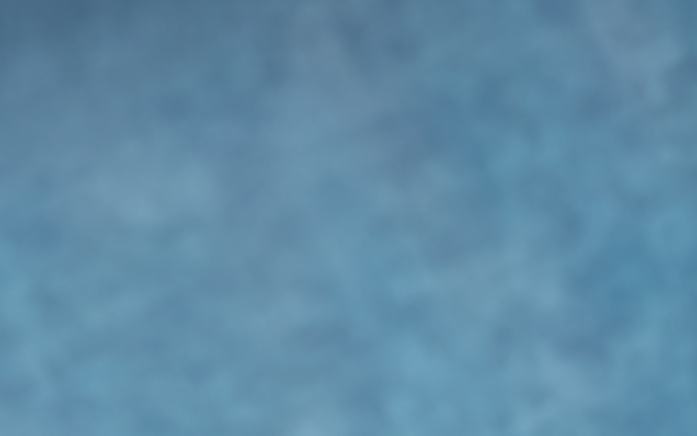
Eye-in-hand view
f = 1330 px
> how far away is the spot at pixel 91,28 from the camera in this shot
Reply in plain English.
Roughly 0.196 m from the viewpoint.
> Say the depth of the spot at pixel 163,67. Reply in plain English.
Estimated at 0.200 m.
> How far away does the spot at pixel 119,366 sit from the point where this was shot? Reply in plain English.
0.206 m.
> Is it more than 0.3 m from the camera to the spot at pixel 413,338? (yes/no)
No.
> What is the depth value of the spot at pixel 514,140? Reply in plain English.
It's 0.214 m away.
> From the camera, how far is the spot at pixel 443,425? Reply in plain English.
It's about 0.220 m away.
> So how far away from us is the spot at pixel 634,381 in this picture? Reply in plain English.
It's 0.226 m away.
